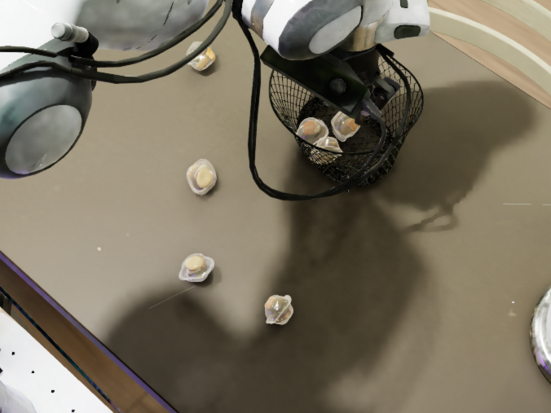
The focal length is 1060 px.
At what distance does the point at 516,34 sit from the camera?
8.713ft

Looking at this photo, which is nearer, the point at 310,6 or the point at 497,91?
the point at 310,6

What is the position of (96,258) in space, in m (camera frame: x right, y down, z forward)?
(-0.229, 0.067, 1.354)

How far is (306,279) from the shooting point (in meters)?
1.330

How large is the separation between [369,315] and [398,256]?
0.091 m

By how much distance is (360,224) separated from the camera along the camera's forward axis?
136.6 centimetres

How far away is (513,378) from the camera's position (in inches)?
49.49

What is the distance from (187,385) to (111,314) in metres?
0.137

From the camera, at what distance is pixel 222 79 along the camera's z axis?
58.59 inches

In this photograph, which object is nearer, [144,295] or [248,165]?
[144,295]

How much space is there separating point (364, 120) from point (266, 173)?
0.155 meters

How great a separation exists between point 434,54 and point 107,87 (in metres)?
0.466

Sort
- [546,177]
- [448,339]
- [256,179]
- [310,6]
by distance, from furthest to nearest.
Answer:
[546,177]
[448,339]
[256,179]
[310,6]

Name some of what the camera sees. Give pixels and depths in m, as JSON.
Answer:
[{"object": "black wire mesh basket", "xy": [302, 142], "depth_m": 1.332}, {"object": "clear plastic food package", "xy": [199, 176], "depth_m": 1.372}, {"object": "cream wooden chair", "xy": [530, 13], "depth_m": 1.646}, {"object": "silver metallic ring", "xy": [538, 335], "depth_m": 1.259}]

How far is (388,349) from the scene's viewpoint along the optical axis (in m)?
1.280

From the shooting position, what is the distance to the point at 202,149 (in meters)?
1.431

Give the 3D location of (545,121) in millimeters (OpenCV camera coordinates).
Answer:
(367, -115, 1435)

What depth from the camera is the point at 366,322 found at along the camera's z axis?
1299mm
